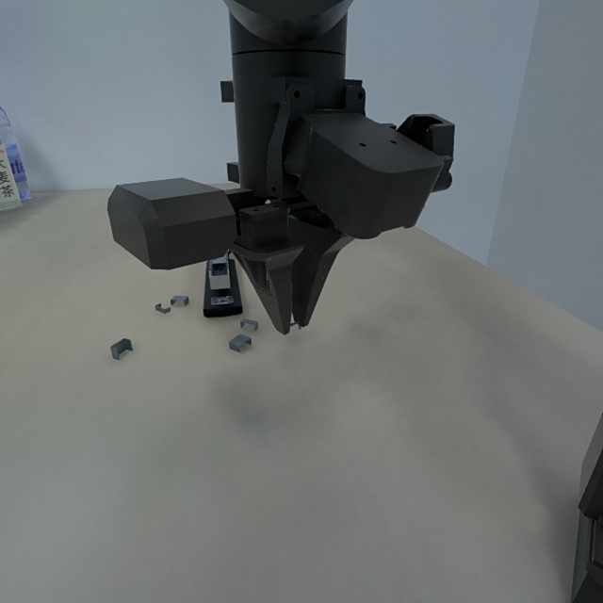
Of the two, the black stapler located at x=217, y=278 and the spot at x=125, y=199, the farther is the black stapler located at x=217, y=278.
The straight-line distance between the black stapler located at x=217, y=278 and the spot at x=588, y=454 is 25.6cm.
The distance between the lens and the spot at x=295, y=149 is 18.0cm.
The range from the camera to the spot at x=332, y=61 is 18.7cm.
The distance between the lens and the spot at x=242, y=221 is 20.3cm.
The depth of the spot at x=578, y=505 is 14.0cm.
